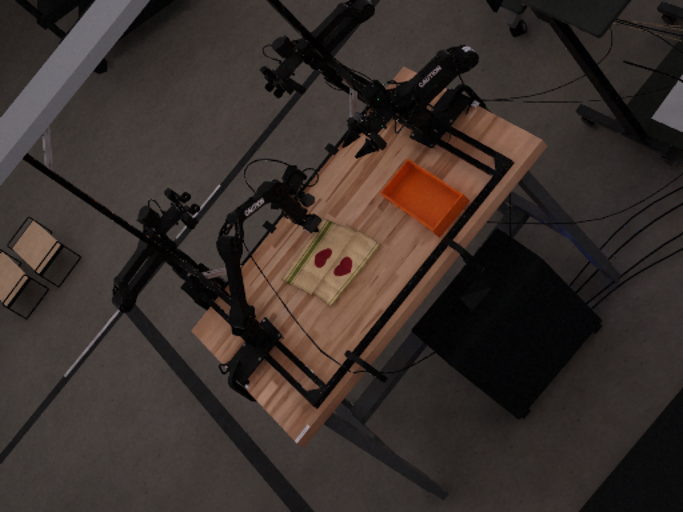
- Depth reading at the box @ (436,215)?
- Approximately 385 cm
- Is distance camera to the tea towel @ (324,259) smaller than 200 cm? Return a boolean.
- False
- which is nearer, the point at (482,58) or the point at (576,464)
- The point at (576,464)
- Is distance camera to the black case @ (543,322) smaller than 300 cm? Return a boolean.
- False
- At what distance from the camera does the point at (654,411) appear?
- Approximately 401 cm
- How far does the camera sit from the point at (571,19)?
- Approximately 373 cm
